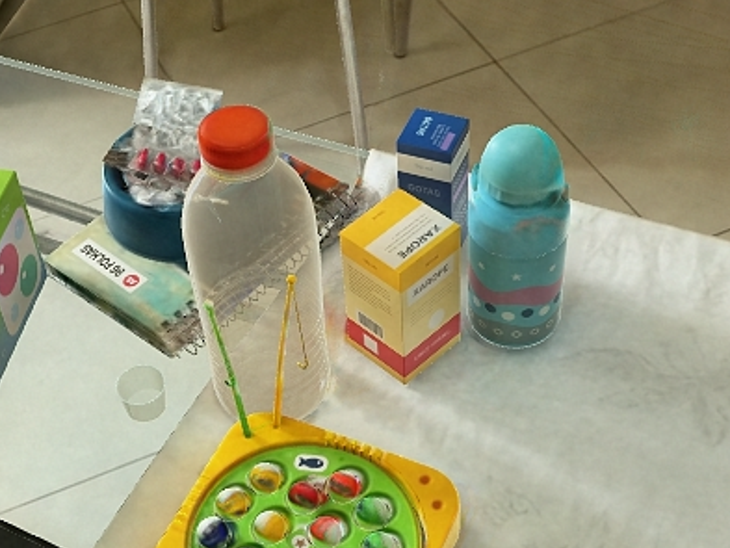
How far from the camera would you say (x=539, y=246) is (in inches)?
33.50

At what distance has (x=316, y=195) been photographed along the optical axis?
1019mm

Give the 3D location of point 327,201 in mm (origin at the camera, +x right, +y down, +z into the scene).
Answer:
(-28, -56, 1002)

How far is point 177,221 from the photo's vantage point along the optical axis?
3.127 feet

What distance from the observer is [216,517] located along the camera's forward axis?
0.797 metres

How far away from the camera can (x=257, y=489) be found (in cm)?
81.6

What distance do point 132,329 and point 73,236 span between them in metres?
0.101

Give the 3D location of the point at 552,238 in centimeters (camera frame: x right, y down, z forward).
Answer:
(11.9, -2.3, 85.2)

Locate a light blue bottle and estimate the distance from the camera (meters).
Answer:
(513, 305), 0.891 meters

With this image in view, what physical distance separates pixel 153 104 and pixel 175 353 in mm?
205

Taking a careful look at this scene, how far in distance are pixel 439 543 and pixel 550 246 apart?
0.205m

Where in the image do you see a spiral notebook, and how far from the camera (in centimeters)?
(171,324), 93.5 centimeters

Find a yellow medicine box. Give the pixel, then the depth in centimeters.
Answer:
(424,260), 83.8 centimeters

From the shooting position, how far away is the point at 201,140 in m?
0.732

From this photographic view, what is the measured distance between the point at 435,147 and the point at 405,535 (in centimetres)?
26.8

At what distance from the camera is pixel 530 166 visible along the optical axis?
32.17 inches

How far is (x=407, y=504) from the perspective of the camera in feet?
2.652
